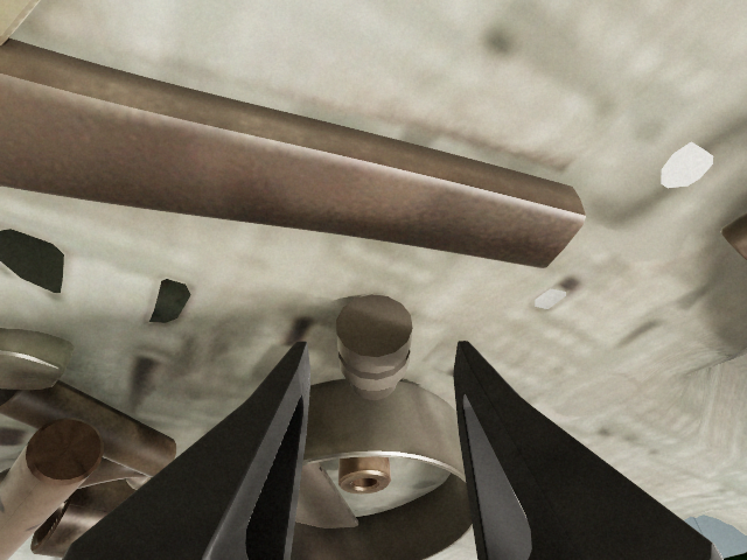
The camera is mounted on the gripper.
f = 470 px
**Question:** how far left-right is pixel 573,378 relative to the hand
Use cm. Just the number. Positive means left.
**Answer:** -7.1

**Question:** How much further along its pointing direction must the tool tip go to reach the level of pixel 573,378 in cm? Just the number.
**Answer:** 2.2

**Question:** How far apart are the jaw tips and pixel 656,432 in cm? Just the number.
**Answer:** 13.8

